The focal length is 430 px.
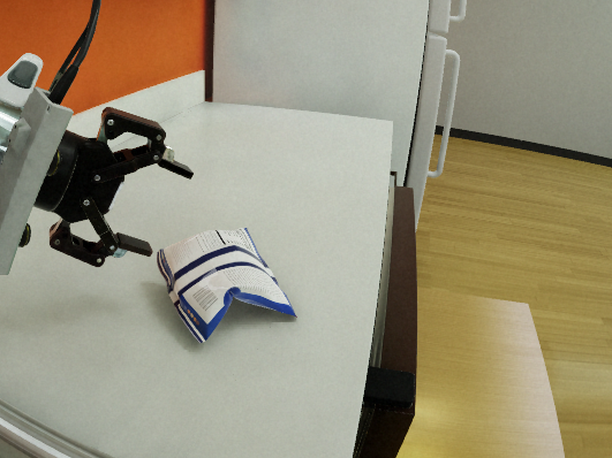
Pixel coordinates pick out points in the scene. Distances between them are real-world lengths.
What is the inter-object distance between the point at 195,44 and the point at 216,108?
0.214 metres

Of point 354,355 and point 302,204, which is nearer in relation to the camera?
point 354,355

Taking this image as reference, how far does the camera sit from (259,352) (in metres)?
0.407

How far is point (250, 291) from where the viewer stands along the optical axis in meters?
0.419

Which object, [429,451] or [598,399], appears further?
[598,399]

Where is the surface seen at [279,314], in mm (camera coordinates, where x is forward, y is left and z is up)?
(461, 28, -93)

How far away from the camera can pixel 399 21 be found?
3.860 feet

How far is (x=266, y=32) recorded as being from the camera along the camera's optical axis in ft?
4.175

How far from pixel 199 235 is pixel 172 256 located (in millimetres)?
38

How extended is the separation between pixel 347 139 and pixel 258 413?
2.657ft

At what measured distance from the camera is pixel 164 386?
355 millimetres

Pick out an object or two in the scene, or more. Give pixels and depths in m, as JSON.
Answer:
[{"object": "snack packet", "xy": [202, 258], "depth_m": 0.435}]

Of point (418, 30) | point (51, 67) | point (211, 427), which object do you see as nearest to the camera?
point (211, 427)

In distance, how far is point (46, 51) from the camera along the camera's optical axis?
62.4 centimetres

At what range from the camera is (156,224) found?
0.607m

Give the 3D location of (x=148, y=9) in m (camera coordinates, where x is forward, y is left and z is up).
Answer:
(0.907, 0.383, 0.534)

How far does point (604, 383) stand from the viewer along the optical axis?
4.629 feet

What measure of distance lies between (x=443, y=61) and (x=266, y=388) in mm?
1157
